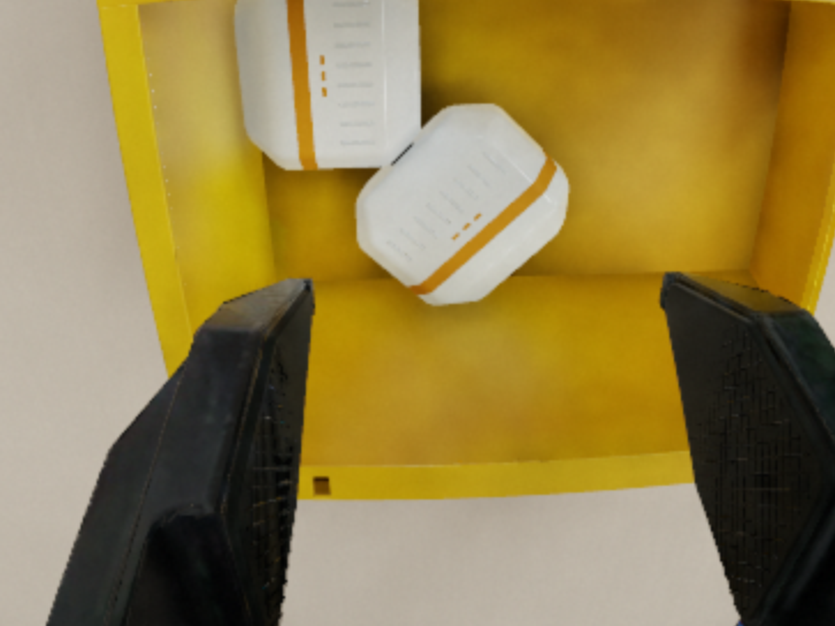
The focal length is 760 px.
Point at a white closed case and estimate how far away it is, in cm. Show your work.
Location: (498, 208)
Edge pixels: (393, 276), (531, 138)
Span in pixels = sqrt((531 - 393)^2 + (276 - 138)^2) = 195 px
Actual span: about 5.1 cm
Depth = focal length * actual span / span in pixels = 760 * 5.1 / 195 = 19.9 cm
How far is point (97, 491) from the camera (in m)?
0.066
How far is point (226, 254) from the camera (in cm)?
16.8
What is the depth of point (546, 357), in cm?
18.6
